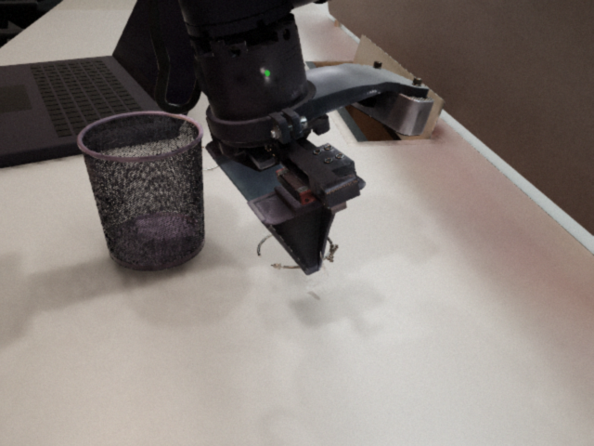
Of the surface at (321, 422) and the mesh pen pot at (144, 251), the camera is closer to the surface at (321, 422).
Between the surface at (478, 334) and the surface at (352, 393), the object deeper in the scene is the surface at (478, 334).
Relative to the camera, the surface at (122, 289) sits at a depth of 37.1 cm.
